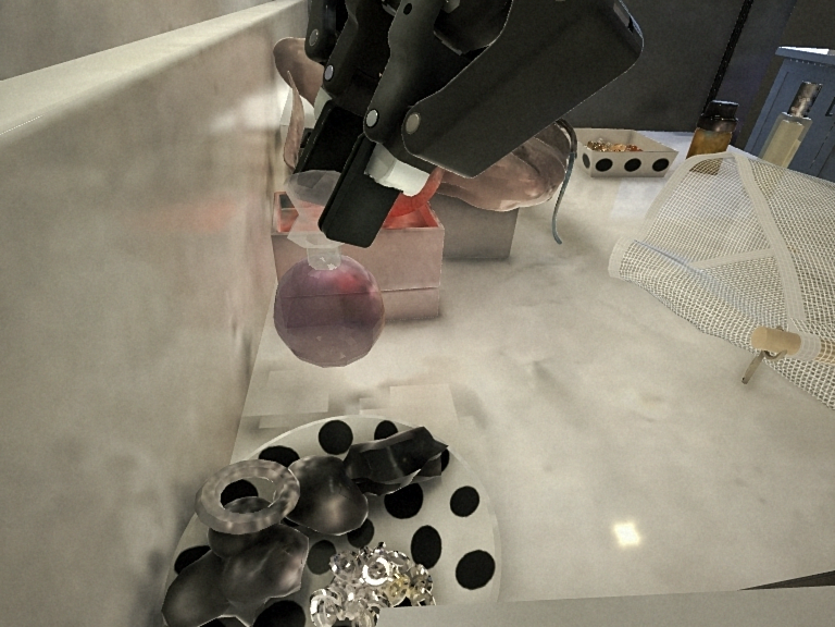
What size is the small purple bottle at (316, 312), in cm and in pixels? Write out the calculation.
Real size: about 4.5 cm
Endpoints: (274, 315), (384, 308)
Size in pixels = sqrt((384 - 274)^2 + (315 - 308)^2) = 110 px
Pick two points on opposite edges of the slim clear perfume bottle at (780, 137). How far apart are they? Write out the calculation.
Real size: about 3.4 cm
Endpoints: (769, 132), (798, 146)
Size in pixels = sqrt((798 - 769)^2 + (146 - 132)^2) = 32 px
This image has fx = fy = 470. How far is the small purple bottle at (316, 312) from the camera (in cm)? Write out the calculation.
Distance = focal length * real size / size in pixels = 470 * 4.5 / 110 = 19.2 cm
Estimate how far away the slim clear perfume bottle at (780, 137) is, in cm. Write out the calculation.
Distance = focal length * real size / size in pixels = 470 * 3.4 / 32 = 49.9 cm
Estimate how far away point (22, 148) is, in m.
0.080
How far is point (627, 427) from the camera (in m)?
0.235
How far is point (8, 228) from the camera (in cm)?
7.6
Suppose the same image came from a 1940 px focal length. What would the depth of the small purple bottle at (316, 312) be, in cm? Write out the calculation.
Distance = focal length * real size / size in pixels = 1940 * 4.5 / 110 = 79.4 cm
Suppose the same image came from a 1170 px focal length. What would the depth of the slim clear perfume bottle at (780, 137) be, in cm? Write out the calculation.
Distance = focal length * real size / size in pixels = 1170 * 3.4 / 32 = 124.3 cm
